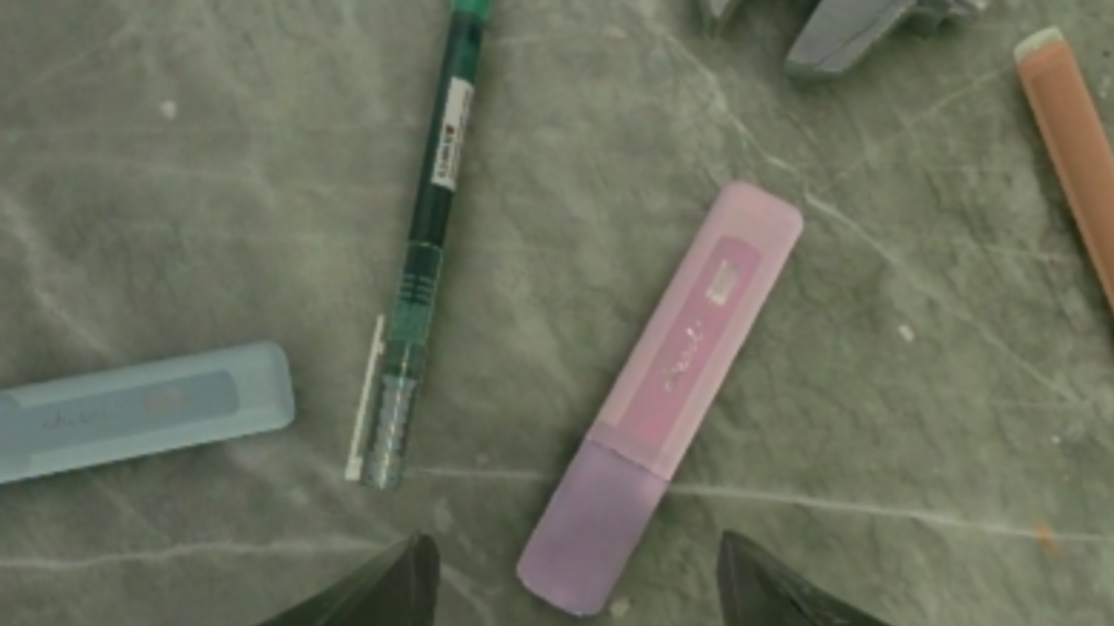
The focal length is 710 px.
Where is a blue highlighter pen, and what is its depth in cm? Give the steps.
Position in the image: (255, 404)
Endpoints: (121, 369), (137, 454)
Apparent size = √((137 − 121)² + (454 − 369)²) = 86 px
True size ≈ 2.3 cm
Distance from the camera = focal length × true size / apparent size = 710 × 2.3 / 86 = 19.0 cm
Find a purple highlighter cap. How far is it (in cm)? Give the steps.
Position in the image: (595, 538)
Endpoints: (549, 602), (627, 460)
Apparent size = √((627 − 549)² + (602 − 460)²) = 162 px
True size ≈ 4.0 cm
Distance from the camera = focal length × true size / apparent size = 710 × 4.0 / 162 = 17.5 cm
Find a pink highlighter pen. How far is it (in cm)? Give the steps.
Position in the image: (675, 390)
Endpoints: (627, 459), (772, 194)
Apparent size = √((772 − 627)² + (459 − 194)²) = 302 px
True size ≈ 7.9 cm
Distance from the camera = focal length × true size / apparent size = 710 × 7.9 / 302 = 18.6 cm
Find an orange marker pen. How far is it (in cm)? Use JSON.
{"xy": [1112, 221], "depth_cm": 18.3}
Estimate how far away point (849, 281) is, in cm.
19.6
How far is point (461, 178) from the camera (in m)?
0.202
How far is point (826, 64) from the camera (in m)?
0.188
